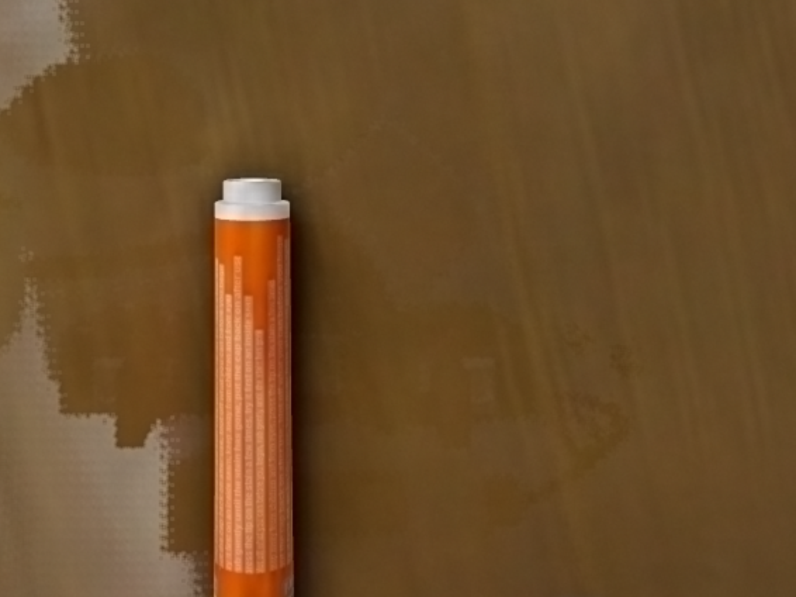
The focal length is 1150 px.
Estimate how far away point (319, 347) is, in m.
0.249
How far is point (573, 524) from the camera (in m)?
0.250
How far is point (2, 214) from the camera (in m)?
0.247
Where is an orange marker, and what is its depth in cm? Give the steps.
Position in the image: (245, 306)
Edges: (215, 437), (290, 437)
Span in the image = 290 - 215 = 75 px
Real span ≈ 1.6 cm
Distance = focal length · real span / span in the image = 1150 · 1.6 / 75 = 24.5 cm
